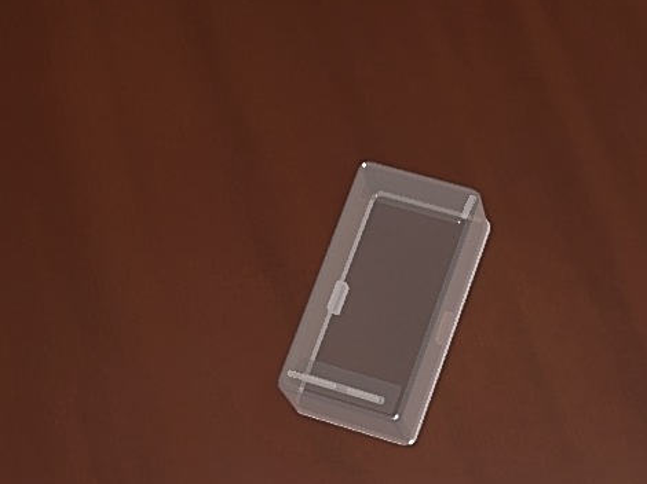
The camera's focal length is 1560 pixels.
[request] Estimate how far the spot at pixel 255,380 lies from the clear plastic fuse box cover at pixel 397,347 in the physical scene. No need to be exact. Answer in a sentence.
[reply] Between the clear plastic fuse box cover at pixel 397,347 and the spot at pixel 255,380, the distance is 0.04 m.
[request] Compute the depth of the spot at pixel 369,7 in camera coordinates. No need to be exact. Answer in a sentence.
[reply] Judging by eye, the spot at pixel 369,7 is 0.43 m from the camera.
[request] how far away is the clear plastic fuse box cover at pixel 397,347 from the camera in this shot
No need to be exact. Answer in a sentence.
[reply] The clear plastic fuse box cover at pixel 397,347 sits 0.37 m from the camera.
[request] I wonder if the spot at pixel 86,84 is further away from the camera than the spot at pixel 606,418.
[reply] yes
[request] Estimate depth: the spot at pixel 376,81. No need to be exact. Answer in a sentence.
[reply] The camera's distance to the spot at pixel 376,81 comes out to 0.42 m.
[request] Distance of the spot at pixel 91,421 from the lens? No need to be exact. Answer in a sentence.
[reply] From the viewpoint of this photo, the spot at pixel 91,421 is 0.40 m away.
